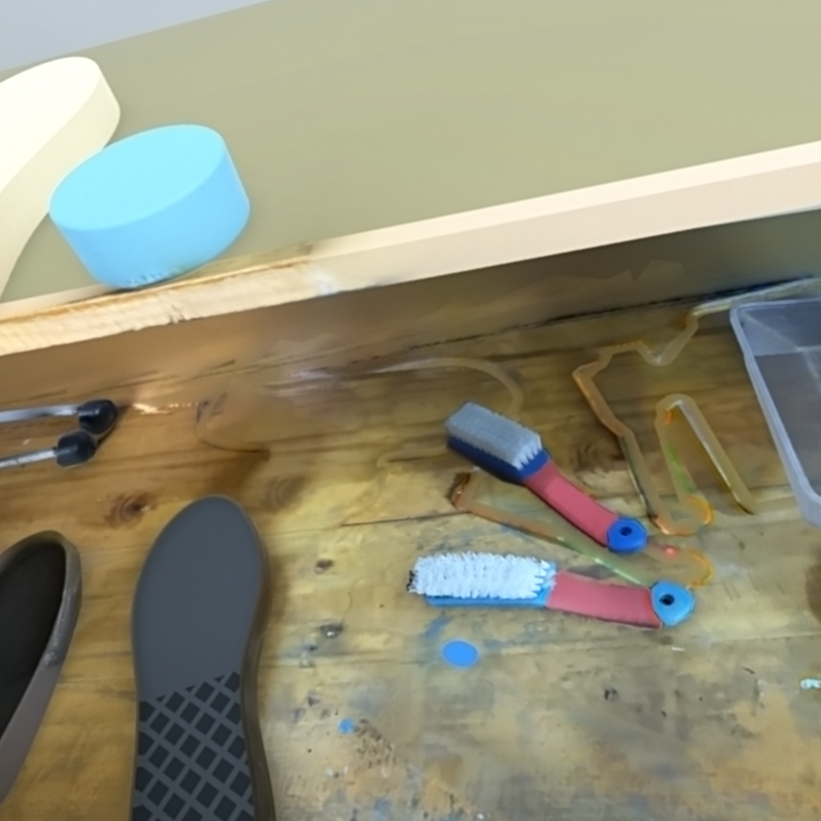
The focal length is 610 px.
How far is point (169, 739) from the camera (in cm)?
37.7
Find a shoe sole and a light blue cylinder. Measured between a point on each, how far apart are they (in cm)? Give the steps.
Shoe sole: pixel (203, 661), depth ≈ 40.8 cm
Light blue cylinder: pixel (160, 225), depth ≈ 23.1 cm
Gap across the image ≈ 23.6 cm
Depth gap = 40.8 - 23.1 = 17.7 cm
Total distance = √(gap across the image² + depth gap²) = √(23.6² + 17.7²) = 29.5 cm
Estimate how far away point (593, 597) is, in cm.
39.1
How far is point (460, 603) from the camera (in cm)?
40.8
